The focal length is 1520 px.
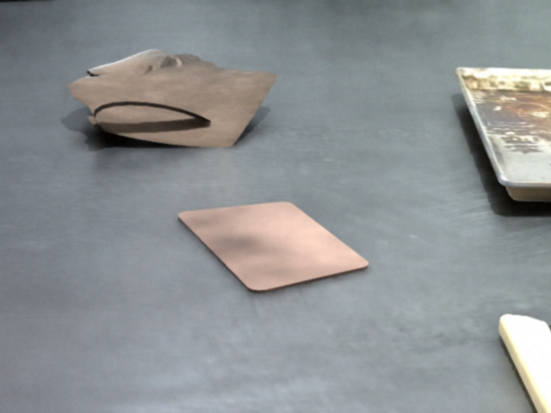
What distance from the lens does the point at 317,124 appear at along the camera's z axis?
1.285 m

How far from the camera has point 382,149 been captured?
1217 millimetres

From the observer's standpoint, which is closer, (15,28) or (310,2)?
(15,28)

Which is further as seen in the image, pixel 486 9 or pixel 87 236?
pixel 486 9

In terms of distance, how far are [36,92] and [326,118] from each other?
0.907ft

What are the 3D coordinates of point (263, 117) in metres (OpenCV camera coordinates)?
(-0.010, -0.076, 1.305)

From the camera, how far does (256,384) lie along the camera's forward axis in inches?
32.41

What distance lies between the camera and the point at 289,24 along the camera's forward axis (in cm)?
163.9

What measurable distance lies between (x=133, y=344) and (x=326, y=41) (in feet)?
2.449

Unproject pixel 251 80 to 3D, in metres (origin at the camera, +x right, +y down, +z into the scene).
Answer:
(-0.020, -0.109, 1.310)

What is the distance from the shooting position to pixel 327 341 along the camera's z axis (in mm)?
875

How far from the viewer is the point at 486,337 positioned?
0.877m

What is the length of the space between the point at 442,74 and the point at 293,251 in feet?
1.591

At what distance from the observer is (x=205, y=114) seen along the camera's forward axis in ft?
4.151

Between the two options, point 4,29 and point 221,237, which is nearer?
point 221,237

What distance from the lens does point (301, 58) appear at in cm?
150.0

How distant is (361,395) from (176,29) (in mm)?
874
